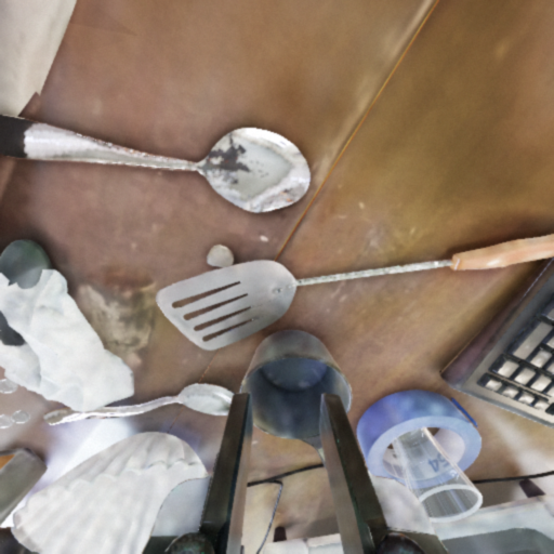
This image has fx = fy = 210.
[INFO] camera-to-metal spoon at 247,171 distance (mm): 134
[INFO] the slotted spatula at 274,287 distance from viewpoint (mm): 155
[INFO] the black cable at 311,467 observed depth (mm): 246
